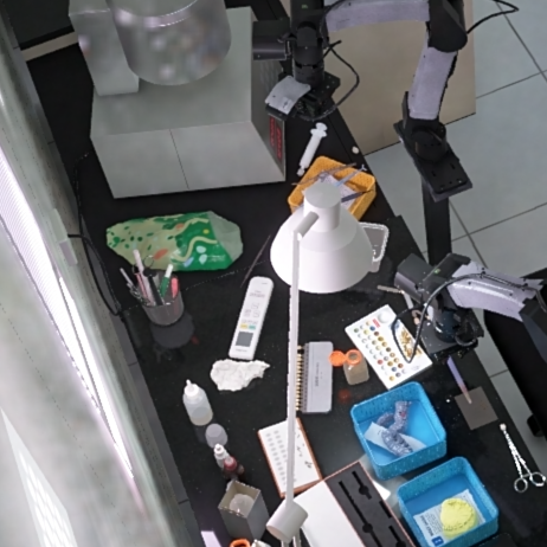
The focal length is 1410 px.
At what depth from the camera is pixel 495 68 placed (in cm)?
391.8

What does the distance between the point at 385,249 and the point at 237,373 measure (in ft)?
1.261

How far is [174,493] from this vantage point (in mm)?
3332

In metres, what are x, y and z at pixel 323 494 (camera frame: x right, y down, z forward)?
(0.086, 0.378, 2.416)

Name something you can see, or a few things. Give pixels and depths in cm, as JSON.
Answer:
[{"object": "dark grey box", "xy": [242, 527], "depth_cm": 236.1}, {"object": "open rectangular box", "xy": [340, 534], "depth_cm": 237.3}, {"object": "crumpled white tissue", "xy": [233, 375], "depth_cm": 258.6}]

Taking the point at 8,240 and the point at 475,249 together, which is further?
the point at 475,249

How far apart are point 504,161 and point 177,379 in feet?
4.781

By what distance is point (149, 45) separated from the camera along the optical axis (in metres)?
2.569

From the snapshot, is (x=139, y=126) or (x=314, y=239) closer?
(x=314, y=239)

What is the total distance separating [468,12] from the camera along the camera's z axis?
3512 mm

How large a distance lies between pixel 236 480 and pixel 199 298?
16.29 inches

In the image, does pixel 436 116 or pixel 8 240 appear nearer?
pixel 8 240

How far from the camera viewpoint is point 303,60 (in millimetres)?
2538

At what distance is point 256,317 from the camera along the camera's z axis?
8.686 ft

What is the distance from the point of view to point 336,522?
93.89 inches

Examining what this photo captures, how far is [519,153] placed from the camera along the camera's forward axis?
3.743 m

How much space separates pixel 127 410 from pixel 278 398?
297mm

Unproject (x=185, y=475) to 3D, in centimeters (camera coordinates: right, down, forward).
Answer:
(-15.6, 35.7, 250.3)
